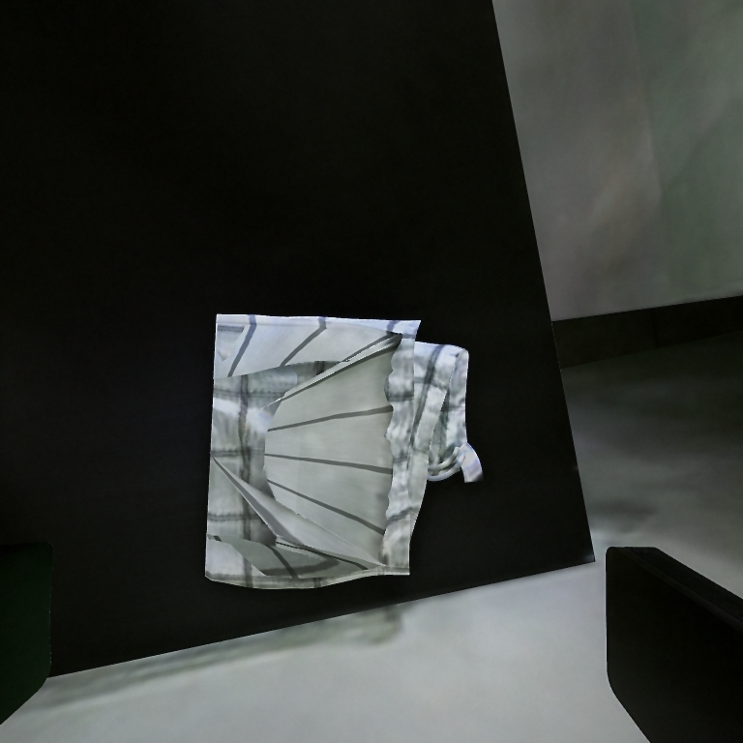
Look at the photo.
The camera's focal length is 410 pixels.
Operator: How wide does the white checkered towel measure? A rough figure will do.
Robot: about 15 cm
